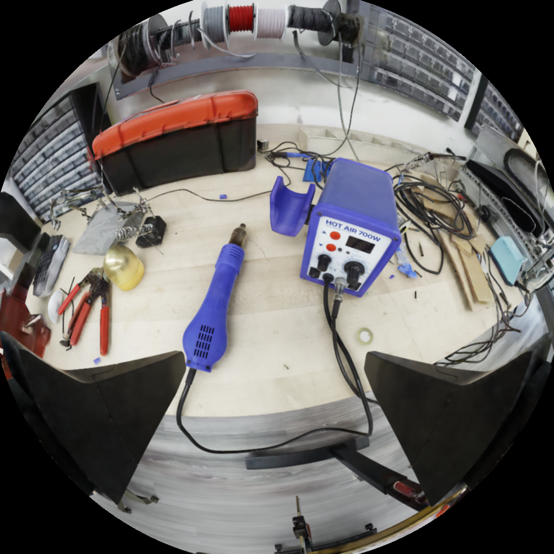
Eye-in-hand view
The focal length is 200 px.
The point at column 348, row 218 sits 180 mm from the camera.
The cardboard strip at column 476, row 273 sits 281 mm from the camera.
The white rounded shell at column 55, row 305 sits 230 mm from the camera.
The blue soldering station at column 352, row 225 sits 188 mm from the camera.
